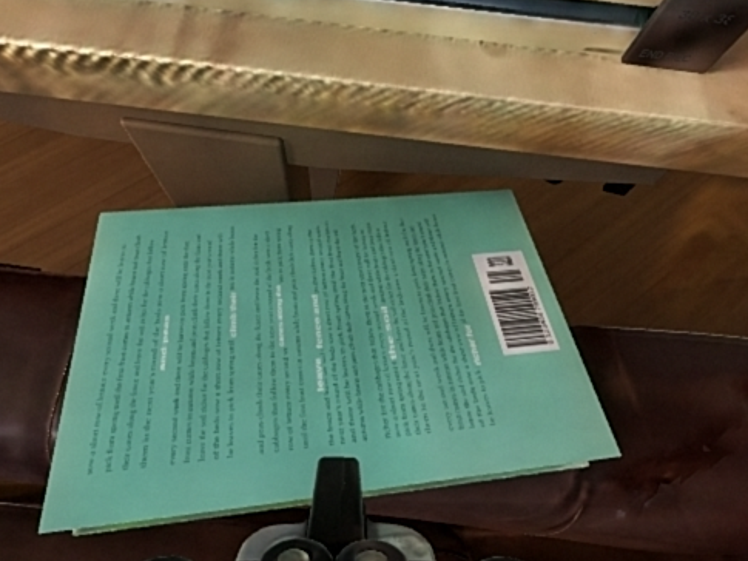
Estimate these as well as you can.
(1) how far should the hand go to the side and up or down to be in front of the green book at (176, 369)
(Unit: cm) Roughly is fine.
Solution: In the plane at right angles to the fingers, the tool must move to align with the green book by 8cm to the left and 1cm up.
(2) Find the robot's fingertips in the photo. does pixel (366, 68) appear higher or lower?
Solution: In the photo, pixel (366, 68) appears higher than the robot's fingertips.
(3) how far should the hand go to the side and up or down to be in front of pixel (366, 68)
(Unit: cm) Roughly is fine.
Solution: In the plane at right angles to the fingers, the tool must move to align with pixel (366, 68) by 1cm to the right and 15cm up.
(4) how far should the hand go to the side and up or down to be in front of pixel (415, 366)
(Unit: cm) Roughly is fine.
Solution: In the plane at right angles to the fingers, the tool must move to align with pixel (415, 366) by 3cm to the right and 1cm up.
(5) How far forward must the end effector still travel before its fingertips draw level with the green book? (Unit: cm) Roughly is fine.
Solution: Only counting the approach direction, the green book is forward of the fingertip plane by 8cm.
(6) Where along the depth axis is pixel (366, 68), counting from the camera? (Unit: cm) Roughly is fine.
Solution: From the viewpoint of this photo, pixel (366, 68) is 19cm away.
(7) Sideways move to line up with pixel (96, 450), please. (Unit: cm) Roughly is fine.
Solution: The side-to-side move that centers the gripper on pixel (96, 450) is 10cm to the left.
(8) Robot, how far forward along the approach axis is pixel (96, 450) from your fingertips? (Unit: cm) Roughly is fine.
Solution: The forward offset of pixel (96, 450) from the gripper's fingertips along the tool axis is 6cm.
